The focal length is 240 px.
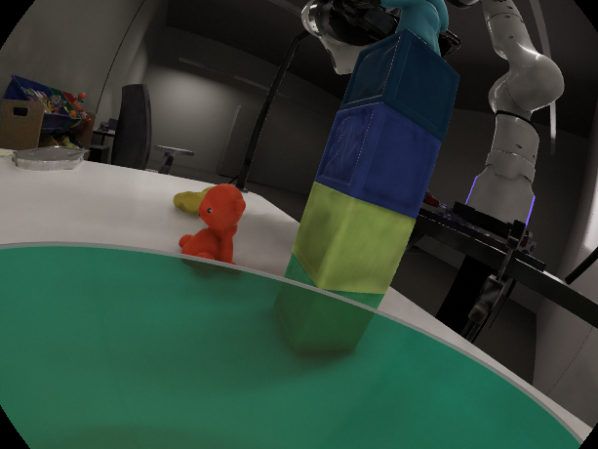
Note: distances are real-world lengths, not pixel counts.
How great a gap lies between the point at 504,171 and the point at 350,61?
0.353m

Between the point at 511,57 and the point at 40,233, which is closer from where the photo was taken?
the point at 40,233

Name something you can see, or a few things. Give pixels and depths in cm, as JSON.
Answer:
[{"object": "light green block", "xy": [341, 234], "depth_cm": 12.7}, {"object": "chair", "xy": [127, 153], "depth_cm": 109.5}, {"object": "grey mounting plate", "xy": [69, 161], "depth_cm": 32.9}, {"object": "red orange toy animal", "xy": [219, 245], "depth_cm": 21.9}, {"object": "dark blue block", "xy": [378, 68], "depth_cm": 12.0}]

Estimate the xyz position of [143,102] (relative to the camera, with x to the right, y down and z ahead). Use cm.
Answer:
(-83.5, -65.2, 100.5)

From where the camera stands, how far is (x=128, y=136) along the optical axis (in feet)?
3.526

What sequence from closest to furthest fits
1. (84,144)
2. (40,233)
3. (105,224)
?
(40,233) < (105,224) < (84,144)

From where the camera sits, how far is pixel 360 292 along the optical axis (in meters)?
0.144

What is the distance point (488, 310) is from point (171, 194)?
54.2 centimetres

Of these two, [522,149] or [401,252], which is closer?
[401,252]

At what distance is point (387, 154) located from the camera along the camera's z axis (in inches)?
4.80

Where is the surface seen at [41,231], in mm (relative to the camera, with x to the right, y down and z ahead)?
(-252, 6, 141)

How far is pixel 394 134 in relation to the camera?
119 millimetres

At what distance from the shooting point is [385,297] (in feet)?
0.927

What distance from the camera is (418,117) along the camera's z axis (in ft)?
0.386

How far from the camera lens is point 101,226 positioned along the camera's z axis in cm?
20.6

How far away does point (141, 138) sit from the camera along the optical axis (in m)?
1.078

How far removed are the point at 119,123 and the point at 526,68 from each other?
5.786 feet

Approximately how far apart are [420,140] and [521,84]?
1.573 feet
